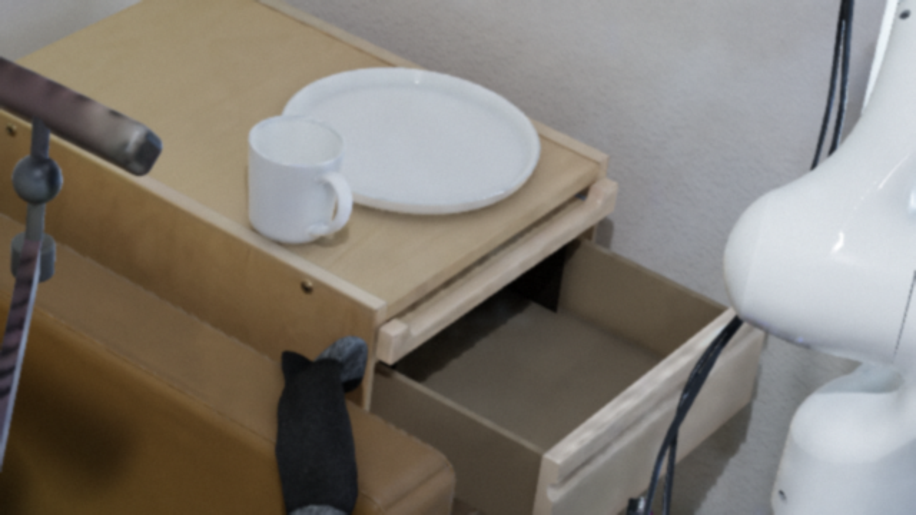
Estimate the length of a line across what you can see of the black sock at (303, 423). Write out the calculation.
Physical size ≈ 7.0 cm
Edge pixels: (277, 422), (352, 427)
Apparent size = sqrt((352 - 277)^2 + (427 - 422)^2) = 75 px
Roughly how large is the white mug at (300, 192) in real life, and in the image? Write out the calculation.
Physical size ≈ 12.3 cm
Edge pixels: (300, 116), (300, 243)
Apparent size = 243 - 116 = 127 px
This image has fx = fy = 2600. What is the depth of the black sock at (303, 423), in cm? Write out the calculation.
Distance from the camera = focal length * physical size / apparent size = 2600 * 7.0 / 75 = 242.7 cm
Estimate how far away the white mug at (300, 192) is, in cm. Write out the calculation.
Distance from the camera = focal length * physical size / apparent size = 2600 * 12.3 / 127 = 251.8 cm
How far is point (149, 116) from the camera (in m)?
2.650
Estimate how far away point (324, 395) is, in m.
2.289
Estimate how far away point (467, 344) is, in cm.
268.6
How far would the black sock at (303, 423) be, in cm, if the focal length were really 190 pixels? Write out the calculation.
Distance from the camera = focal length * physical size / apparent size = 190 * 7.0 / 75 = 17.7 cm
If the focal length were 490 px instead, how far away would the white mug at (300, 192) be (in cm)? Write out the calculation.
Distance from the camera = focal length * physical size / apparent size = 490 * 12.3 / 127 = 47.5 cm
